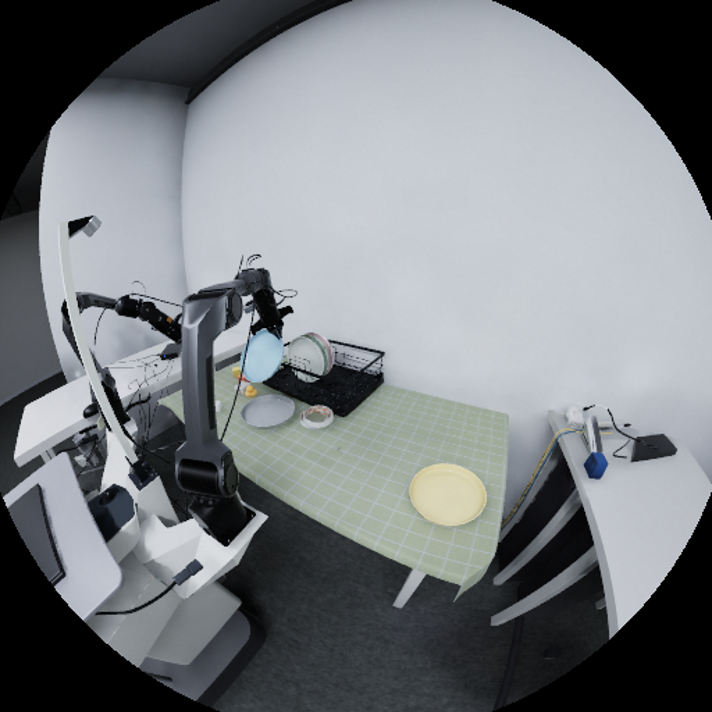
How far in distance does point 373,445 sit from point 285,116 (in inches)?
55.70

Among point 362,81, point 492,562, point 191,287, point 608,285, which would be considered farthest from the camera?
point 191,287

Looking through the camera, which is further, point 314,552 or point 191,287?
point 191,287

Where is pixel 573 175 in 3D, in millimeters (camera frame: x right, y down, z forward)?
(646, -534, 452)

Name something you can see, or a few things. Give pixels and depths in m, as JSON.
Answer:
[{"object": "black box", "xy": [638, 447], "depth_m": 0.444}, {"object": "black dish rack", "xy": [342, 391], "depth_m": 0.954}, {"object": "grey plate", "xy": [259, 415], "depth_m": 0.815}, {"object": "yellow plate", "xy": [451, 486], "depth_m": 0.550}]

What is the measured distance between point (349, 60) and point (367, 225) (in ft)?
2.654

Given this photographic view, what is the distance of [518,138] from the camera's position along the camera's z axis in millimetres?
492

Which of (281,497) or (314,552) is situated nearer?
(281,497)

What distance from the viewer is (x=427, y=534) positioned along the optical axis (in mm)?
438

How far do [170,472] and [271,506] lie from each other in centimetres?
77.8

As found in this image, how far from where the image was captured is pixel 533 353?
28.43 inches

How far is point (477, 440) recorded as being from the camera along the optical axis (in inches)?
27.59

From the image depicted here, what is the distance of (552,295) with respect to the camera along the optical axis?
63.1 cm

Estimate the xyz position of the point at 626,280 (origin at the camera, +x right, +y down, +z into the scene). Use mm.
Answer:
(825, -231, 468)

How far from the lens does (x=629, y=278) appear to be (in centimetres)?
46.1

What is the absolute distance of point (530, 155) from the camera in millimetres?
498

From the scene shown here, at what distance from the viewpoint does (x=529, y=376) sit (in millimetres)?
751

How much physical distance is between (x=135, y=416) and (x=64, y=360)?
2.294ft
